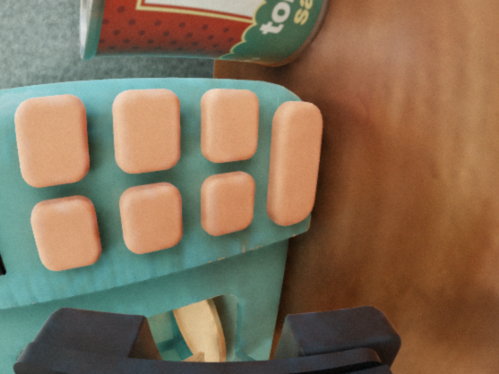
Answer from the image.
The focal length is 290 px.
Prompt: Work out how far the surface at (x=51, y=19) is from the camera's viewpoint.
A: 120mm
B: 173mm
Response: A

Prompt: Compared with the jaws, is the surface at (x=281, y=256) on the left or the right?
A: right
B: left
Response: A

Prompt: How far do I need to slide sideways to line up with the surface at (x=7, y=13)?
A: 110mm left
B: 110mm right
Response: A

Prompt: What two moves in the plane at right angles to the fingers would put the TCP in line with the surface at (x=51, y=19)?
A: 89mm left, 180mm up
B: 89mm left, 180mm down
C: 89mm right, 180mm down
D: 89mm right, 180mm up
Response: A

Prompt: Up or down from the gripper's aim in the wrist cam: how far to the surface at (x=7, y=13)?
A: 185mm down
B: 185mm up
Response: B

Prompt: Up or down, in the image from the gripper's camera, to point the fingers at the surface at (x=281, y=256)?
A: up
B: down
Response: A

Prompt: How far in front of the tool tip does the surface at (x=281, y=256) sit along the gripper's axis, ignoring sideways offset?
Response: 11mm

